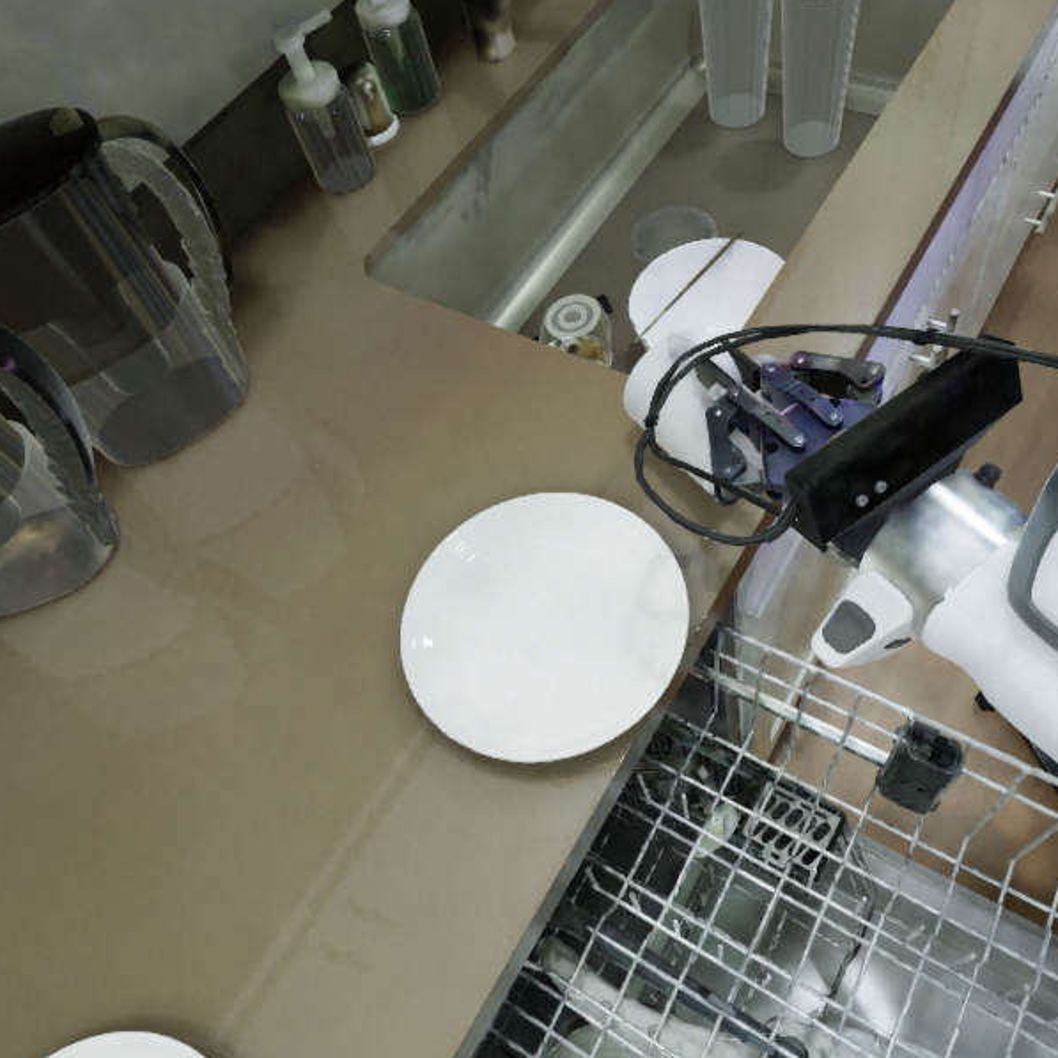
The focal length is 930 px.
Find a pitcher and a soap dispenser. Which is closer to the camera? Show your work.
Pitcher: pixel (139, 321), depth ≈ 70.8 cm
Soap dispenser: pixel (335, 146), depth ≈ 92.7 cm
Depths: 70.8 < 92.7
Answer: pitcher
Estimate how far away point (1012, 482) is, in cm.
167.9
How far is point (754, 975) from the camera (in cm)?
117.6
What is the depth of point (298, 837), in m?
0.614
